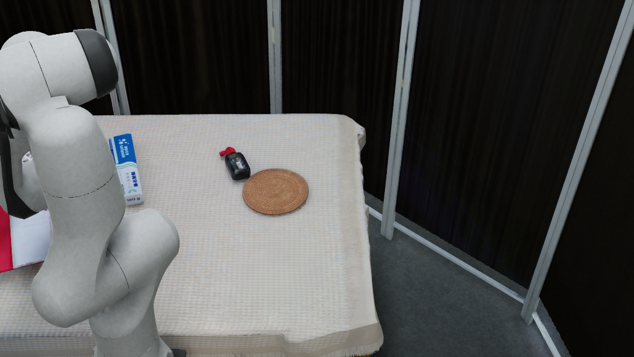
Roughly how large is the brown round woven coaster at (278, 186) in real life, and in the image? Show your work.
Actual span ≈ 16.1 cm
Edges: (242, 191), (308, 191)
Span in the image = 308 - 242 = 66 px
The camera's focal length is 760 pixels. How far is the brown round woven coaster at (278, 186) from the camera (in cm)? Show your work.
Depth = focal length × actual span / span in the image = 760 × 16.1 / 66 = 185.4 cm
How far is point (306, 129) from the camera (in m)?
2.030
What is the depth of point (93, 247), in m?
1.140
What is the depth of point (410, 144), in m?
2.398
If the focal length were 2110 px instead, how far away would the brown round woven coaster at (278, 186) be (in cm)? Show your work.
Depth = focal length × actual span / span in the image = 2110 × 16.1 / 66 = 514.7 cm
